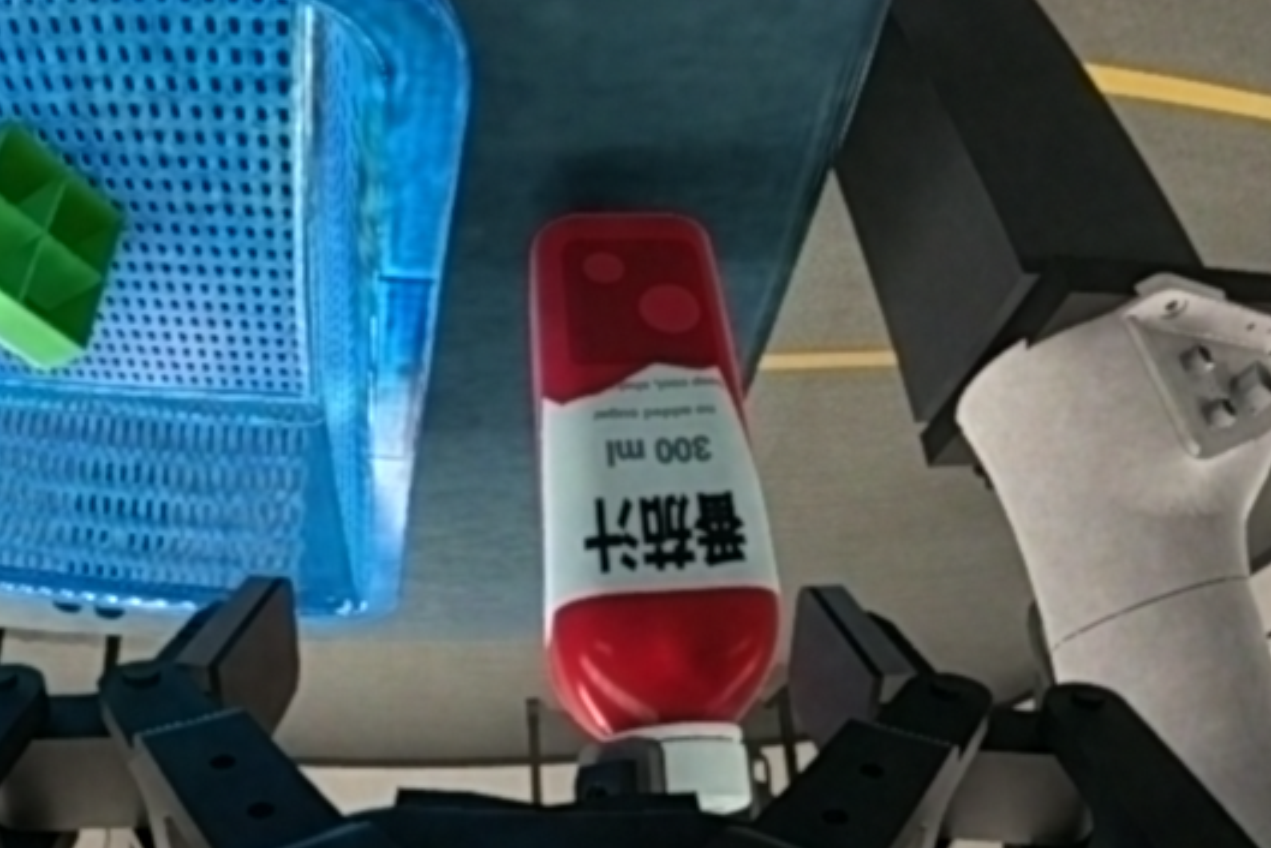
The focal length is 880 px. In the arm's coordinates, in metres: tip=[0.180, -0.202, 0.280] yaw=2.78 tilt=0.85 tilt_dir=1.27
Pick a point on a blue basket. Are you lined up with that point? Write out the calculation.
Blue basket: pixel (400, 78)
Going straight down, the gripper lands at: (515, 4)
Offset right in the picture ≈ -0.022 m
Offset up in the picture ≈ 0.054 m (measured in the arm's xy plane; from this camera angle, the point appears below the landing spot)
Picture right, in the arm's axes = (cos(yaw), sin(yaw)) = (cos(2.78), sin(2.78)) = (-0.935, 0.354)
Picture up, in the arm's axes = (-sin(yaw), cos(yaw)) = (-0.354, -0.935)
Move = offset right × picture right + offset up × picture up = -0.022 × (-0.935, 0.354) + 0.054 × (-0.354, -0.935) = (0.001, -0.058) m
New position = tip + move = (0.180, -0.202) + (0.001, -0.058) = (0.181, -0.260) m
Length of the move = √(0.001² + (-0.058)²) = 0.058 m
Lined up (within 0.02 m)? 0.058 ≥ 0.02, so no
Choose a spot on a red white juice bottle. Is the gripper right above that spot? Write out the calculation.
Red white juice bottle: pixel (601, 337)
Going straight down, the gripper lands at: (515, 4)
Offset right in the picture ≈ 0.023 m
Offset up in the picture ≈ -0.060 m
Picture right, in the arm's axes = (cos(yaw), sin(yaw)) = (cos(2.78), sin(2.78)) = (-0.935, 0.354)
Picture up, in the arm's axes = (-sin(yaw), cos(yaw)) = (-0.354, -0.935)
Move = offset right × picture right + offset up × picture up = 0.023 × (-0.935, 0.354) + (-0.060) × (-0.354, -0.935) = (0.000, 0.064) m
New position = tip + move = (0.180, -0.202) + (0.000, 0.064) = (0.180, -0.138) m
Length of the move = √(0.000² + 0.064²) = 0.064 m
Lined up (within 0.02 m)? 0.064 ≥ 0.02, so no
